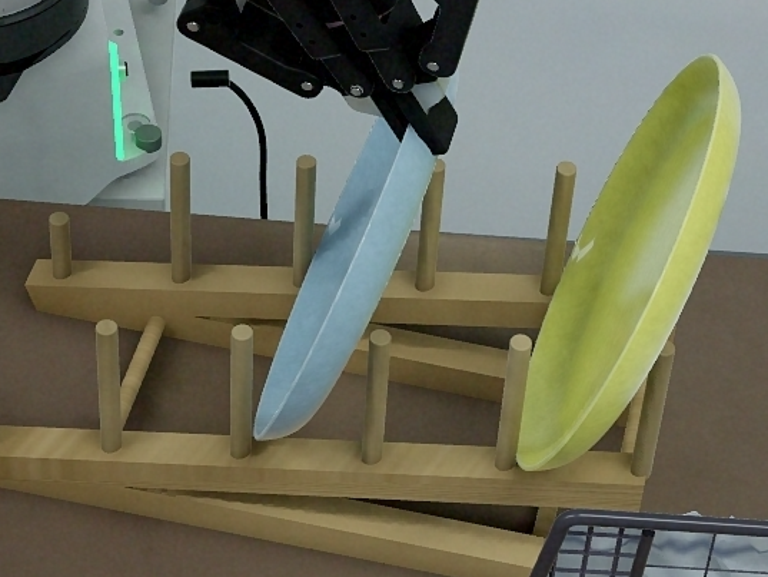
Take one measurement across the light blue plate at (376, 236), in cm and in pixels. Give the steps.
True size ≈ 13.9 cm
Edge pixels: (278, 438), (411, 127)
Size in the image = sqrt((411 - 278)^2 + (438 - 127)^2) = 338 px
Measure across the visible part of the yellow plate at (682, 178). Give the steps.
True size ≈ 17.5 cm
Edge pixels: (538, 470), (726, 67)
Size in the image = sqrt((726 - 538)^2 + (470 - 67)^2) = 445 px
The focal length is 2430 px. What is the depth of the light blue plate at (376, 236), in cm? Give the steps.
Depth = focal length * true size / size in the image = 2430 * 13.9 / 338 = 99.9 cm
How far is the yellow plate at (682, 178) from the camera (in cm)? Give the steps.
Depth = focal length * true size / size in the image = 2430 * 17.5 / 445 = 95.6 cm
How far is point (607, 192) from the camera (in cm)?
108.3
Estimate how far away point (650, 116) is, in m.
1.063
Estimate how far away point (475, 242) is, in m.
1.205
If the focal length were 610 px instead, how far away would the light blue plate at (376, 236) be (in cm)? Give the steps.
Depth = focal length * true size / size in the image = 610 * 13.9 / 338 = 25.1 cm
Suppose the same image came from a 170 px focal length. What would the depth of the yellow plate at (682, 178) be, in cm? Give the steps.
Depth = focal length * true size / size in the image = 170 * 17.5 / 445 = 6.7 cm
